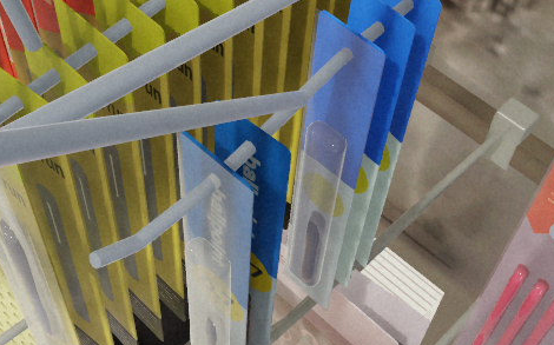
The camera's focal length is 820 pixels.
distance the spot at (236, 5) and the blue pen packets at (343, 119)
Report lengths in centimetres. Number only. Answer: 5.8
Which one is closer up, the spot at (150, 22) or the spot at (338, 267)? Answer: spot at (150, 22)
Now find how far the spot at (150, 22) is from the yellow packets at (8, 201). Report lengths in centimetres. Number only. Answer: 7.3
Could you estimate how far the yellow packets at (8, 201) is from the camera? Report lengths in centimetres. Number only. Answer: 26.4
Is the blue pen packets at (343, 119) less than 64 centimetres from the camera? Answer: Yes.
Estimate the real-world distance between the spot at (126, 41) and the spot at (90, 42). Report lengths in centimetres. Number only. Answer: 1.7
